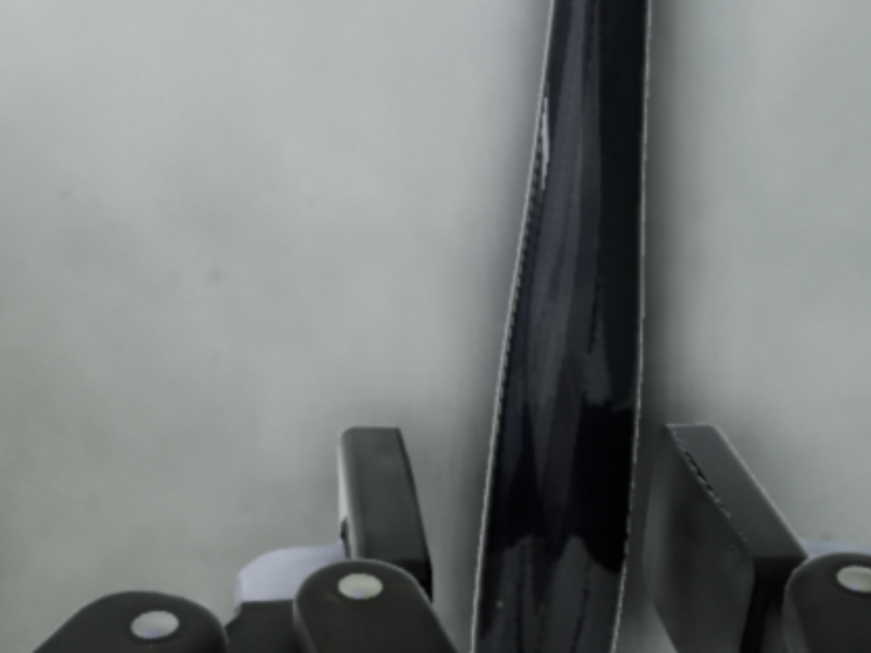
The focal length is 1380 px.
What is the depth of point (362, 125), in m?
0.174
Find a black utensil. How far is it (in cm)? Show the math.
Location: (535, 531)
Opposite edges: (507, 324), (642, 339)
Size in the image = √((642 − 507)² + (339 − 324)²) = 136 px
True size ≈ 1.6 cm
Depth = focal length × true size ÷ size in the image = 1380 × 1.6 ÷ 136 = 16.2 cm
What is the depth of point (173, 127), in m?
0.176
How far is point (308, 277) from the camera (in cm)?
18.0
